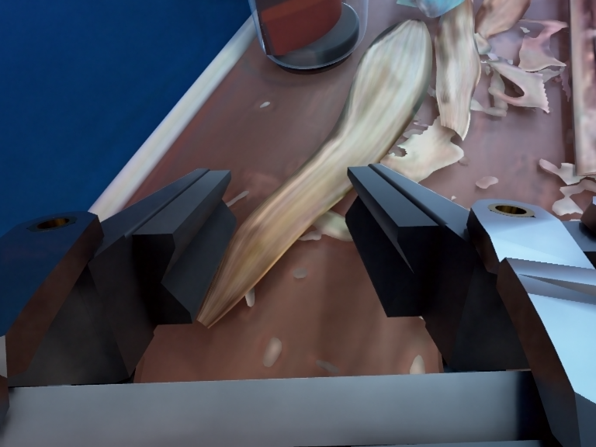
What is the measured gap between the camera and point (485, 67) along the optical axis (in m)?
0.14

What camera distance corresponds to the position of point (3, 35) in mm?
91

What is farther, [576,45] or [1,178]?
[576,45]

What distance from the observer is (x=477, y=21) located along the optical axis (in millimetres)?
153

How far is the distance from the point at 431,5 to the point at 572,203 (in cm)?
11.3

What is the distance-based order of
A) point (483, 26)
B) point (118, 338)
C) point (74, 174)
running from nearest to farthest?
point (118, 338) < point (74, 174) < point (483, 26)

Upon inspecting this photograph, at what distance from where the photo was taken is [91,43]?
11.4 cm

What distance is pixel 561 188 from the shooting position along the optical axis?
10.6 cm

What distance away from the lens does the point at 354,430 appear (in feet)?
0.07

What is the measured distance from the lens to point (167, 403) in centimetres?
2.2

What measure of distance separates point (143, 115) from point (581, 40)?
0.21 meters

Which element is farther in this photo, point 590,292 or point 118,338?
point 118,338

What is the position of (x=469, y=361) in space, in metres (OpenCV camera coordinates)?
(0.030, 0.024, 0.049)

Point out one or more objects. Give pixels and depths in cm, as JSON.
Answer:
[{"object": "broad tan husk leaf", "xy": [380, 73], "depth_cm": 12.7}, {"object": "husk scrap", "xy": [521, 78], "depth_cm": 12.8}, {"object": "long narrow husk strip", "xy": [455, 24], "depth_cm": 15.1}]

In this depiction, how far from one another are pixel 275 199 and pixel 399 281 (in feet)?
0.17

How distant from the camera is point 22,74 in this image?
0.10 meters

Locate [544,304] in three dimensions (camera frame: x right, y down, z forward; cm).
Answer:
(2.1, 0.7, 2.4)

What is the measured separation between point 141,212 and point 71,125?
0.09 meters
